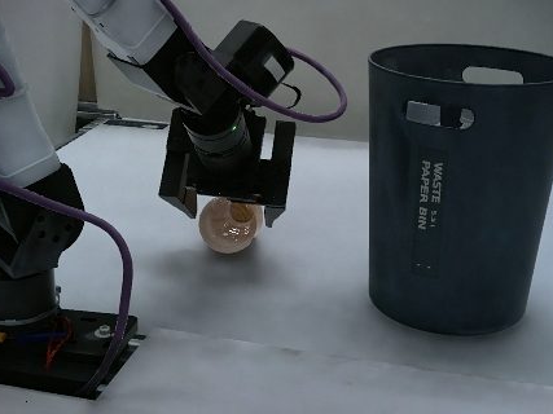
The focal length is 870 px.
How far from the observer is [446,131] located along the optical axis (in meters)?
0.741

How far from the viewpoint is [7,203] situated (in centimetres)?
69.1

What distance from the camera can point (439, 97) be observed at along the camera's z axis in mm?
732

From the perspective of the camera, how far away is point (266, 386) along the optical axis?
0.721 m

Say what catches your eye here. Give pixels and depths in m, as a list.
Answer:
- dark grey bin [422,247]: 0.793 m

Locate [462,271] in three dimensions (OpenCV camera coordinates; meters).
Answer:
(0.170, 0.058, 0.790)

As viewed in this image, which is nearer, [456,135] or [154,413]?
[154,413]

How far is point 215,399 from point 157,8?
32.7 cm

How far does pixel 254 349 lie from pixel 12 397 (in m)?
0.210

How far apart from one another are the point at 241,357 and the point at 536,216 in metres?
0.299

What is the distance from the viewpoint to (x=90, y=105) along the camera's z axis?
1664mm

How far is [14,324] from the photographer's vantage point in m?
0.733

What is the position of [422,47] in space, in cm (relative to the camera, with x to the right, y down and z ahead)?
(15.0, -16.4, 88.9)

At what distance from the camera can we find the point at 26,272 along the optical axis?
0.713 m

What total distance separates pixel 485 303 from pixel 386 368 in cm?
12.3

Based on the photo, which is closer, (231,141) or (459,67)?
(231,141)

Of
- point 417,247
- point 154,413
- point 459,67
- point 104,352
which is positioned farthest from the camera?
point 459,67

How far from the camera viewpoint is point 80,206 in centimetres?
73.4
